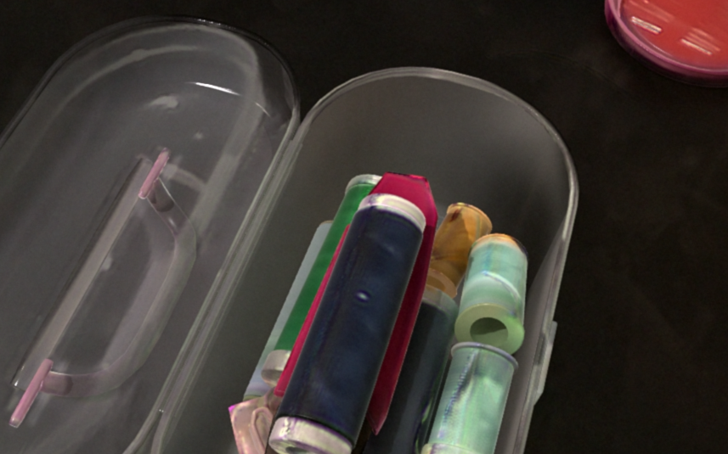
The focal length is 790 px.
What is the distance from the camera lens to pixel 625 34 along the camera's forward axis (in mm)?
269

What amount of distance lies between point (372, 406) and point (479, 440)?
0.02 meters

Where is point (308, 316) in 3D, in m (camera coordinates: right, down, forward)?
(-0.013, 0.020, 0.179)

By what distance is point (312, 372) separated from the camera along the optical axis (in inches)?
6.07

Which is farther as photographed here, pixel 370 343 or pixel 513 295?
pixel 513 295

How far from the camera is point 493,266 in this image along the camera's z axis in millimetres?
197

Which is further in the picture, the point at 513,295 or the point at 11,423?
the point at 513,295

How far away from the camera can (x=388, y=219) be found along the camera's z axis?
0.17 m

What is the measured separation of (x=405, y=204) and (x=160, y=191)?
62mm

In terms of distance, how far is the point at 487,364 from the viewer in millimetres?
176

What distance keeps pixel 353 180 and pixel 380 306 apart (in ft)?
0.17

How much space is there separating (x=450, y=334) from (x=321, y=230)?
4.9cm

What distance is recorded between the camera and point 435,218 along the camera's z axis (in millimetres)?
193

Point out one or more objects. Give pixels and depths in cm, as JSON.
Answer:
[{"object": "navy thread spool", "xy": [339, 383], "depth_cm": 15.3}]

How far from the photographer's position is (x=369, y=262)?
167 mm

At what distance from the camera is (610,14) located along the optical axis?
27.5 centimetres

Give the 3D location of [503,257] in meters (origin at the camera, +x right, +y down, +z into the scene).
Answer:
(0.035, 0.008, 0.200)
